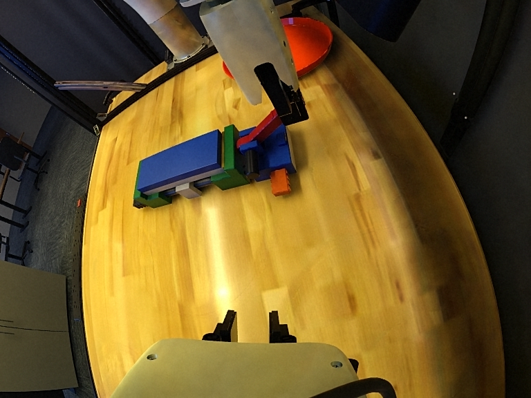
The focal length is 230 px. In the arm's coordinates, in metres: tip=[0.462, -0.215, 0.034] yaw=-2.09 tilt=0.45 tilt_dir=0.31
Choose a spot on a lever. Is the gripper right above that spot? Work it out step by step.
Lever: at (269, 126)
Where the gripper would land: (286, 312)
Offset right in the picture ≈ 0.005 m, after correcting for the viewing angle (in raw pixels, the point is left of the landing spot)
Offset up in the picture ≈ 0.221 m
Picture right, in the arm's axes = (cos(yaw), sin(yaw)) = (cos(-2.09), sin(-2.09)) = (-0.496, -0.868)
Picture up, in the arm's axes = (-sin(yaw), cos(yaw)) = (0.868, -0.496)
Move = offset right × picture right + offset up × picture up = 0.005 × (-0.496, -0.868) + 0.221 × (0.868, -0.496) = (0.189, -0.114) m
Goal = tip + move = (0.462, -0.215) + (0.189, -0.114) = (0.651, -0.329) m
Length of the move = √(0.189² + (-0.114)²) = 0.221 m
Lined up (within 0.02 m)? 0.221 ≥ 0.02, so no
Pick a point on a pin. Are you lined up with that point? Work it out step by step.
Pin: at (250, 159)
Where the gripper would land: (286, 312)
Offset right in the picture ≈ -0.028 m
Offset up in the picture ≈ 0.190 m
Picture right, in the arm's axes = (cos(yaw), sin(yaw)) = (cos(-2.09), sin(-2.09)) = (-0.496, -0.868)
Picture up, in the arm's axes = (-sin(yaw), cos(yaw)) = (0.868, -0.496)
Move = offset right × picture right + offset up × picture up = -0.028 × (-0.496, -0.868) + 0.190 × (0.868, -0.496) = (0.179, -0.070) m
Goal = tip + move = (0.462, -0.215) + (0.179, -0.070) = (0.641, -0.285) m
Length of the move = √(0.179² + (-0.070)²) = 0.192 m
Lined up (within 0.02 m)? 0.192 ≥ 0.02, so no
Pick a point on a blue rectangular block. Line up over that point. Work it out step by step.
Blue rectangular block: at (159, 165)
Where the gripper would land: (286, 312)
Offset right in the picture ≈ -0.185 m
Offset up in the picture ≈ 0.211 m
Picture right, in the arm's axes = (cos(yaw), sin(yaw)) = (cos(-2.09), sin(-2.09)) = (-0.496, -0.868)
Picture up, in the arm's axes = (-sin(yaw), cos(yaw)) = (0.868, -0.496)
Move = offset right × picture right + offset up × picture up = -0.185 × (-0.496, -0.868) + 0.211 × (0.868, -0.496) = (0.275, 0.056) m
Goal = tip + move = (0.462, -0.215) + (0.275, 0.056) = (0.737, -0.159) m
Length of the move = √(0.275² + 0.056²) = 0.281 m
Lined up already (within 0.02 m)? 0.281 ≥ 0.02, so no
